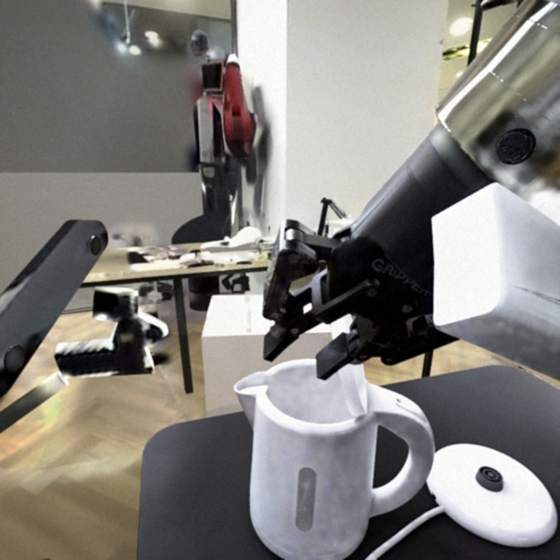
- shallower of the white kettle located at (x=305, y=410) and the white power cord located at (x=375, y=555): the white power cord
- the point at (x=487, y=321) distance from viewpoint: 86 mm
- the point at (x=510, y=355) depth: 103 mm
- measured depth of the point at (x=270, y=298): 213 mm
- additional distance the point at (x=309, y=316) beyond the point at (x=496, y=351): 122 mm
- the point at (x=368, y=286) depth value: 199 mm
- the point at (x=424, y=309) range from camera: 221 mm
